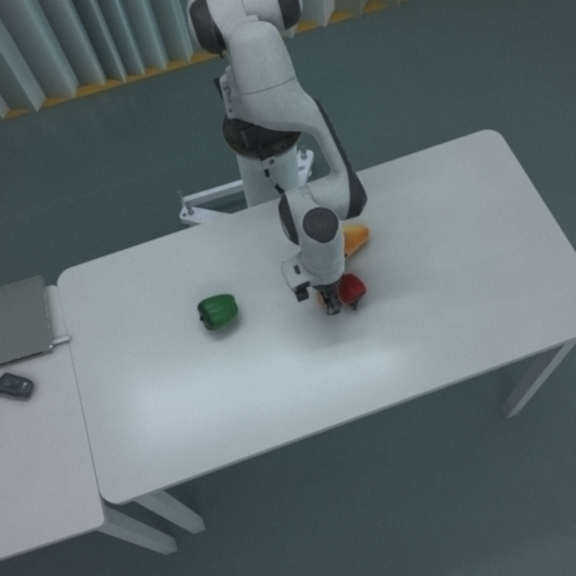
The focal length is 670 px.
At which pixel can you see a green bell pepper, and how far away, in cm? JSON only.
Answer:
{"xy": [212, 315], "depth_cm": 150.5}

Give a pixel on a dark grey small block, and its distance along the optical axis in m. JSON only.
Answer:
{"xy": [12, 381], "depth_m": 1.529}

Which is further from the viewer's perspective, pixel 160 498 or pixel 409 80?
pixel 409 80

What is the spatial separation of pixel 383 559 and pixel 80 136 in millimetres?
2125

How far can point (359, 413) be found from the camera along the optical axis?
1457mm

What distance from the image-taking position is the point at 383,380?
1.485 meters

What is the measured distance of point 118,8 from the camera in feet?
8.998

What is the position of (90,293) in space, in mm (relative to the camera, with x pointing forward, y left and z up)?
(1641, 484, -14)

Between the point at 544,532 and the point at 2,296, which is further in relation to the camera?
the point at 544,532

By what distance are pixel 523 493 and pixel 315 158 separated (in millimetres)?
1510

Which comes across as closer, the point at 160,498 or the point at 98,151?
the point at 160,498

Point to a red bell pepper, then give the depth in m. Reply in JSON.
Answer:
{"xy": [352, 293], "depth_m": 1.520}

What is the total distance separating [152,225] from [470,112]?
4.650ft

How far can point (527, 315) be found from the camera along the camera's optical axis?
152.6cm

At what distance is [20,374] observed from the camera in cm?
156.1

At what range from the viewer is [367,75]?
2.982 meters

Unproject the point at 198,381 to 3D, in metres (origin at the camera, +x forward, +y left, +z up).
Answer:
(1.518, 0.202, -0.212)

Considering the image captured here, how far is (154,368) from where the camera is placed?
1.542m

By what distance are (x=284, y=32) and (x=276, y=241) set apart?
5.894 feet

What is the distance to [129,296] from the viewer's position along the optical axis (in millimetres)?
1630
